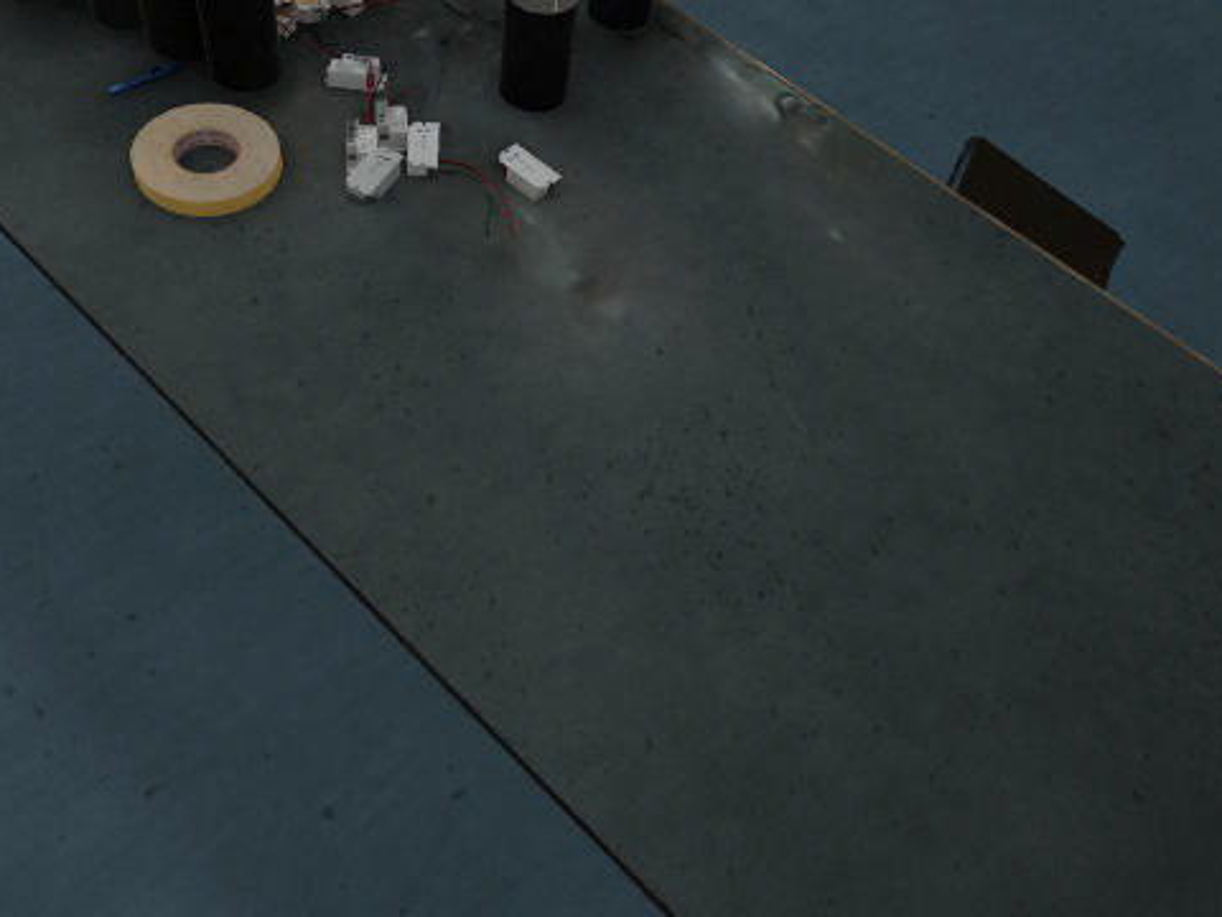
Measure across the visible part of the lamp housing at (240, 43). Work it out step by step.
Real span ≈ 10.2 cm
Edges: (206, 48), (279, 39)
Span in the image = sqrt((279 - 206)^2 + (48 - 39)^2) = 74 px
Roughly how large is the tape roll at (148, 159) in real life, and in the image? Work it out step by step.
Real span ≈ 19.7 cm
Edges: (129, 160), (281, 160)
Span in the image = 281 - 129 = 152 px
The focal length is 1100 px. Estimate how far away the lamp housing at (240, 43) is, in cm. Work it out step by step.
Distance = focal length * real span / span in the image = 1100 * 10.2 / 74 = 151.6 cm
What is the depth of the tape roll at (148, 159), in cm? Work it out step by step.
Distance = focal length * real span / span in the image = 1100 * 19.7 / 152 = 142.6 cm
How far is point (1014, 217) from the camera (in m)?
2.048
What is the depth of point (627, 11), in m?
1.742
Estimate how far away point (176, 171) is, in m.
1.462
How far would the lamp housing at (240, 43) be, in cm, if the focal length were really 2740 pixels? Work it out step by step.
Distance = focal length * real span / span in the image = 2740 * 10.2 / 74 = 377.7 cm
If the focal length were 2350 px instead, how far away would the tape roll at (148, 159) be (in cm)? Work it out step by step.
Distance = focal length * real span / span in the image = 2350 * 19.7 / 152 = 304.6 cm
